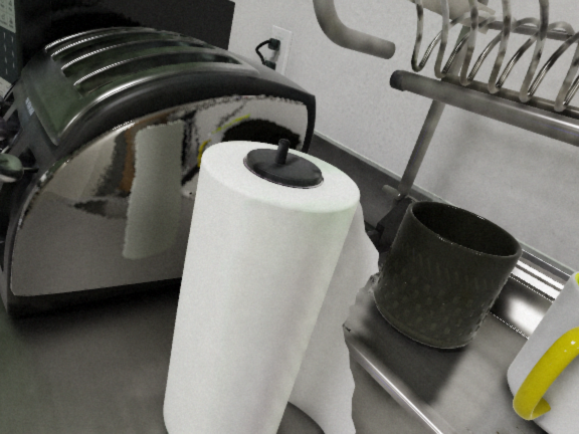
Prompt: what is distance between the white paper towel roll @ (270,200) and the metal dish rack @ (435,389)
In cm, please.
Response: 22.4 cm

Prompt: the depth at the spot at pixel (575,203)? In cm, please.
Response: 42.4 cm

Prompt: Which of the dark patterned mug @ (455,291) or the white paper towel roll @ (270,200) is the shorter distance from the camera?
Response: the white paper towel roll

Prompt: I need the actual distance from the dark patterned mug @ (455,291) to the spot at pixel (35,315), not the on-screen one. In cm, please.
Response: 34.6 cm

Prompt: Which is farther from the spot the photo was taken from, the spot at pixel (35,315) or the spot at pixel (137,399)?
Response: the spot at pixel (35,315)

